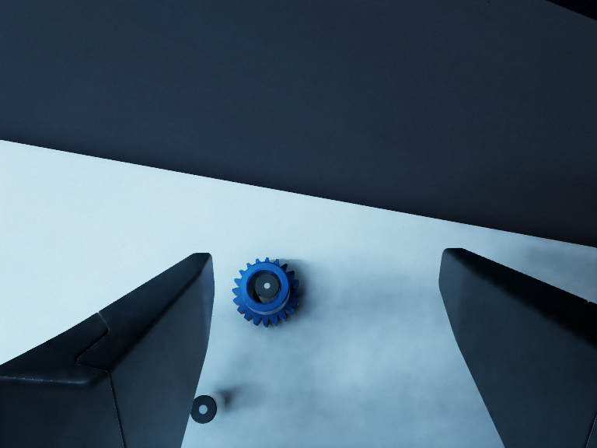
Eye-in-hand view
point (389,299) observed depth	16.2 cm
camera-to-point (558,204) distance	18.1 cm
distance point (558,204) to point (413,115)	6.5 cm
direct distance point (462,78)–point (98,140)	15.0 cm
